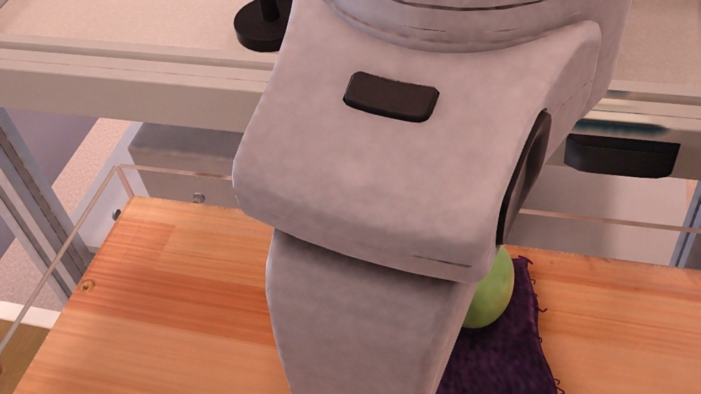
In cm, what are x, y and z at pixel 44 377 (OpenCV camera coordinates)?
(-14.0, 8.3, 34.6)

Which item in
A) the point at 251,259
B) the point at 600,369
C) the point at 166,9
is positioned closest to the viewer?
the point at 600,369

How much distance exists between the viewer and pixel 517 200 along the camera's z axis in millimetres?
179

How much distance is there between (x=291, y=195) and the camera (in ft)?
0.559

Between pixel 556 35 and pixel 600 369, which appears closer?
pixel 556 35

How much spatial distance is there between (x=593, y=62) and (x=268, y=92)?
0.262ft

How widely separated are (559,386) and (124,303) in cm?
20.7

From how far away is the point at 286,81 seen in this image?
183 mm

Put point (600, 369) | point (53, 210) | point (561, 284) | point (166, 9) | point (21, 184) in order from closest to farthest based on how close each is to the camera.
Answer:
point (600, 369)
point (561, 284)
point (166, 9)
point (21, 184)
point (53, 210)

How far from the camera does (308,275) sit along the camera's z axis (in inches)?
7.42

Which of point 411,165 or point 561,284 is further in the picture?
point 561,284

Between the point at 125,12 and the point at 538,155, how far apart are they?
0.531 m

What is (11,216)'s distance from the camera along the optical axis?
2.441ft

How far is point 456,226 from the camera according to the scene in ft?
0.521

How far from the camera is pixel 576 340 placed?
330 millimetres

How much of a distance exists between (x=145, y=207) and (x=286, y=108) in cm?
25.3

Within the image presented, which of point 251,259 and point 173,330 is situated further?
point 251,259

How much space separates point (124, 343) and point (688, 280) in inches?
10.32

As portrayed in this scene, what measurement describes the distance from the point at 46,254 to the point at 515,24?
714 millimetres

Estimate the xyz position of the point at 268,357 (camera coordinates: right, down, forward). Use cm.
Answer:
(-3.7, 7.2, 34.1)

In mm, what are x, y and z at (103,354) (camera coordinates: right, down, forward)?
(-115, 73, 351)

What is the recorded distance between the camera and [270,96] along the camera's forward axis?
0.182 m

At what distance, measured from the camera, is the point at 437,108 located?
0.170 m
